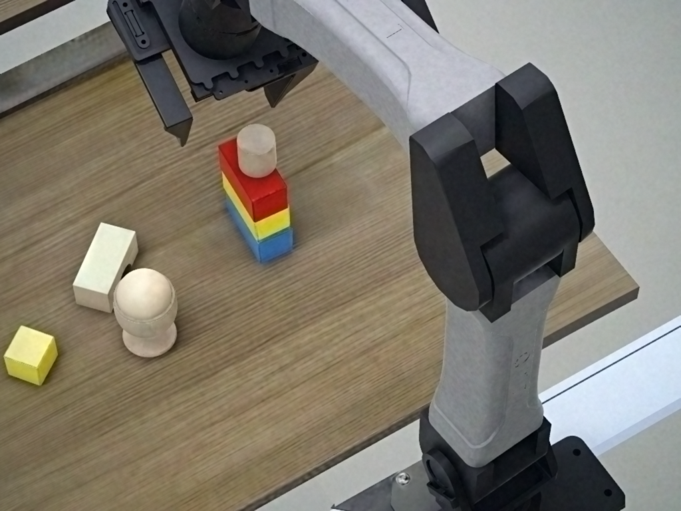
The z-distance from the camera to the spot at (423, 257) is 1.31 metres.
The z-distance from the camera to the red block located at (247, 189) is 1.66 metres.
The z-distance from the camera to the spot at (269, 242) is 1.71 metres.
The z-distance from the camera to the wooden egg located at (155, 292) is 1.63 metres.
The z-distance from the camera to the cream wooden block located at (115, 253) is 1.70 metres.
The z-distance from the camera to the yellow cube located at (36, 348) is 1.65 metres.
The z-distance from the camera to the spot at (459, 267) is 1.27 metres.
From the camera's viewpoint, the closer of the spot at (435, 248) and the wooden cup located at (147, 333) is the spot at (435, 248).
